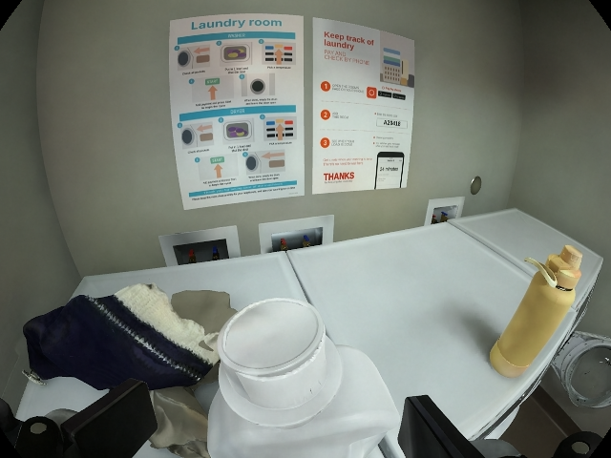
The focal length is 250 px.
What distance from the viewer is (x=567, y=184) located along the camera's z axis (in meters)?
0.829

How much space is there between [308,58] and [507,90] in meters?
1.152

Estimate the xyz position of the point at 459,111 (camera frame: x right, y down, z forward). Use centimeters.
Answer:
(68.2, -52.1, 88.0)

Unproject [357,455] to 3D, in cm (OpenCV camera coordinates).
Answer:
(5.2, 22.7, 17.5)

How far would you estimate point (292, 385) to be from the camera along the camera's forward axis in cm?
9.6

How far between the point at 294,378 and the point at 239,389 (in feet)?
0.101

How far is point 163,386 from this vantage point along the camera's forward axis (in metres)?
0.276

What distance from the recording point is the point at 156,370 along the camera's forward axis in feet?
0.885

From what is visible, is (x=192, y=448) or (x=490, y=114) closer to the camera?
(x=192, y=448)

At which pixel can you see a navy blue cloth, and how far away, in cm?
(80, 338), 26.2 cm

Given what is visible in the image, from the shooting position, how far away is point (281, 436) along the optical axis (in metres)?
0.109

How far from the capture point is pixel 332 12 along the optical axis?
0.592 m

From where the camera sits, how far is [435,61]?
75.2 centimetres

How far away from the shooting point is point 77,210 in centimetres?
60.4

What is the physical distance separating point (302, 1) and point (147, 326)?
3.009 ft

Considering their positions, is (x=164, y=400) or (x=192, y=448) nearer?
(x=192, y=448)

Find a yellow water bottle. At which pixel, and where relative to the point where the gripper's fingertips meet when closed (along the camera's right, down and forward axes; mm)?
(531,315), offset (372, 74, 193)

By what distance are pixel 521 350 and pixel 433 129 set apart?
876 millimetres

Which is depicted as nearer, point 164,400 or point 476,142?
point 164,400
